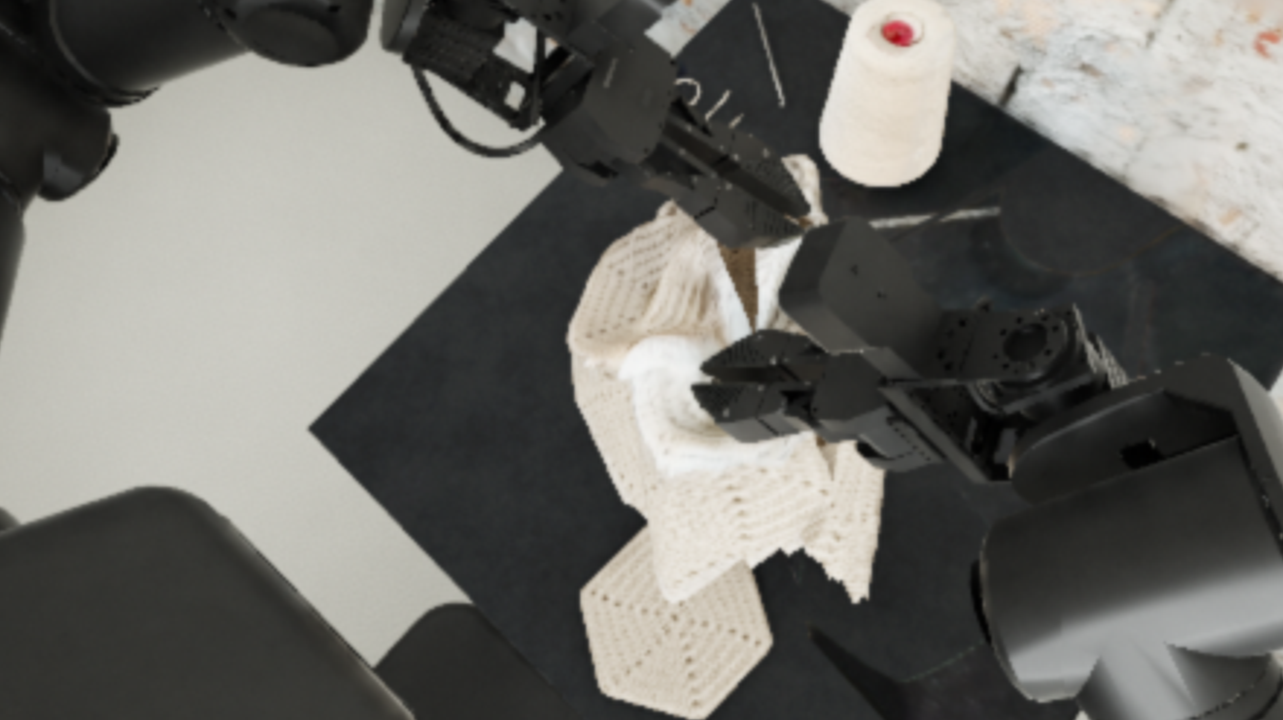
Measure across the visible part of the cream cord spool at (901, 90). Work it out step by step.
Real size ≈ 10.7 cm
Endpoints: (834, 80), (947, 97)
Size in pixels = sqrt((947 - 834)^2 + (97 - 80)^2) = 114 px
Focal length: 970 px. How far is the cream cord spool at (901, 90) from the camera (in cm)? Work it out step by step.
Distance = focal length * real size / size in pixels = 970 * 10.7 / 114 = 91.0 cm
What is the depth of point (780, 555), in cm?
86.8
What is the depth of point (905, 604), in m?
0.847
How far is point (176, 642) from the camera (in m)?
0.279
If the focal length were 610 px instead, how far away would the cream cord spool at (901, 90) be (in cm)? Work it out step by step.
Distance = focal length * real size / size in pixels = 610 * 10.7 / 114 = 57.3 cm
